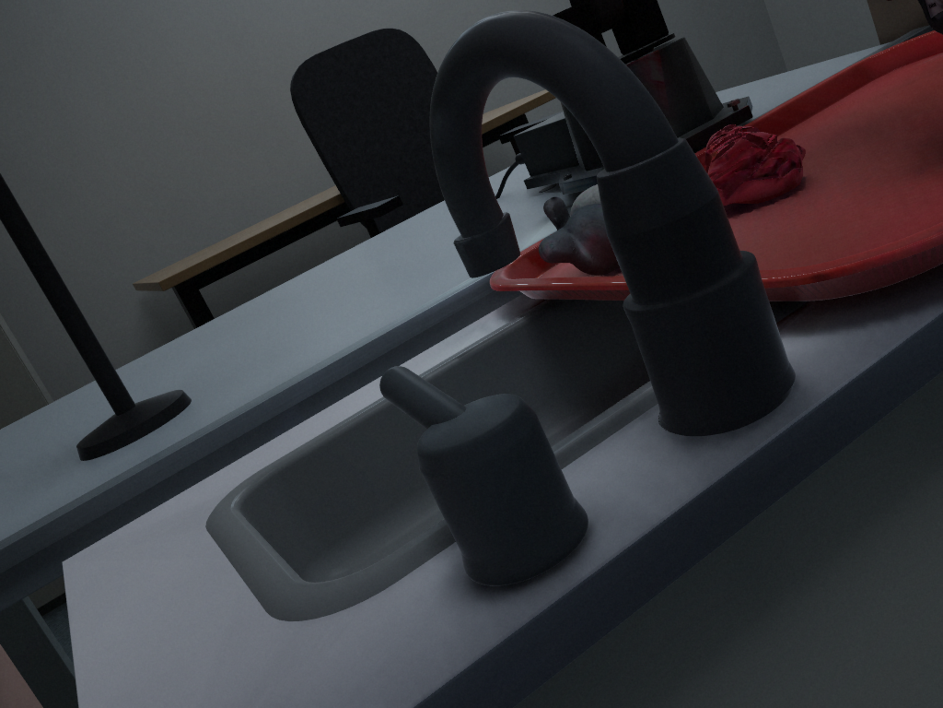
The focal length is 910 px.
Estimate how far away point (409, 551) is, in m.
0.29
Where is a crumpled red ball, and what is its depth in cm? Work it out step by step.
Location: (765, 165)
Opposite edges: (704, 162), (802, 173)
Apparent size = sqrt((802 - 704)**2 + (173 - 162)**2) = 99 px
Physical size ~ 5.2 cm
Depth = focal length * physical size / apparent size = 910 * 5.2 / 99 = 47.8 cm
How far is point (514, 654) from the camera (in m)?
0.23
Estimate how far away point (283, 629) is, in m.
0.28
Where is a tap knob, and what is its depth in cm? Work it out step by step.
Location: (499, 488)
Opposite edges: (429, 488), (544, 434)
Apparent size = sqrt((544 - 429)**2 + (488 - 434)**2) = 127 px
Physical size ~ 3.5 cm
Depth = focal length * physical size / apparent size = 910 * 3.5 / 127 = 25.1 cm
